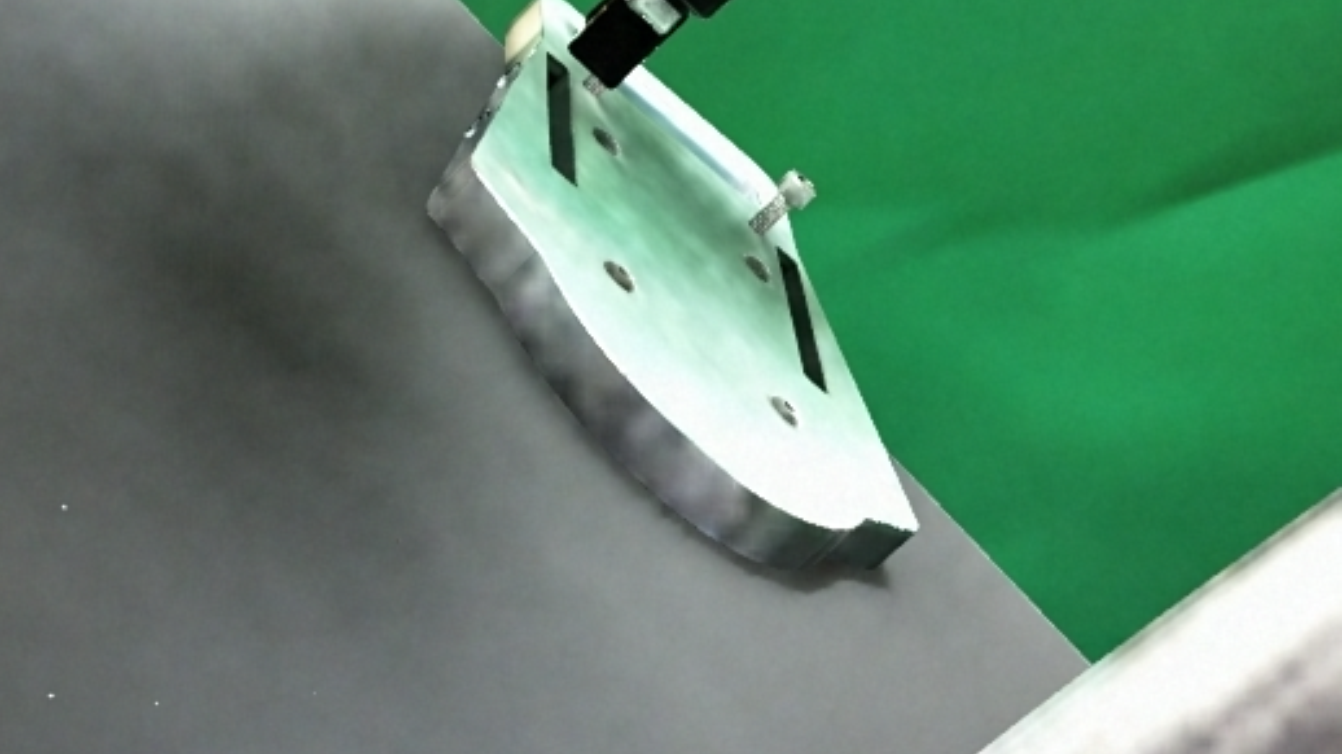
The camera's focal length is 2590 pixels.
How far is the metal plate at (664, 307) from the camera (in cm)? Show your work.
Actual size ≈ 19.0 cm
Edge pixels: (495, 90), (892, 554)
Apparent size = √((892 - 495)² + (554 - 90)²) = 611 px
Distance = focal length · actual size / apparent size = 2590 · 19.0 / 611 = 80.5 cm
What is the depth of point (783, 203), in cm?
91.1
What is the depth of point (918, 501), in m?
0.902
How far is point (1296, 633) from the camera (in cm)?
49.3
